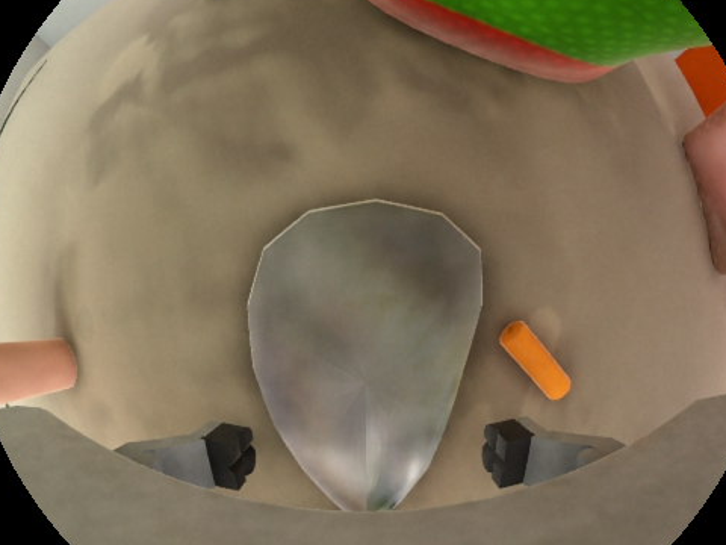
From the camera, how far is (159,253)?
113 millimetres

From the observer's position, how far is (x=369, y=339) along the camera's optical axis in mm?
86

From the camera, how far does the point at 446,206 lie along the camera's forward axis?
0.114 metres

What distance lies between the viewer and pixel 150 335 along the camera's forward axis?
11.0cm

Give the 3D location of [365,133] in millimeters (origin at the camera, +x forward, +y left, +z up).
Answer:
(117, -1, 63)

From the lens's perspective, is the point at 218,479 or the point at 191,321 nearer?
the point at 218,479

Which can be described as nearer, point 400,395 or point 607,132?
point 400,395

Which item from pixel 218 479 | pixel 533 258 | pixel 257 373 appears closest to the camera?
pixel 218 479

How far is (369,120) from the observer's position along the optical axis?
11.8cm

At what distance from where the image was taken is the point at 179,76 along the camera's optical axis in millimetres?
124

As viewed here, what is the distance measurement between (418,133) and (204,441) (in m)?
0.144

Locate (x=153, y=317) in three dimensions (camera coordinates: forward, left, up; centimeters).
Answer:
(11.1, 10.3, -2.2)

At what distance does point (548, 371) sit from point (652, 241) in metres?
0.127

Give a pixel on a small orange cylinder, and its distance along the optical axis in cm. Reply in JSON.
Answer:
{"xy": [518, 344], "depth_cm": 9.6}

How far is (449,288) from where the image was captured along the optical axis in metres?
0.089

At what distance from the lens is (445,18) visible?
0.103m

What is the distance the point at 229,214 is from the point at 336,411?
0.303 ft

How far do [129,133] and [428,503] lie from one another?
26.9cm
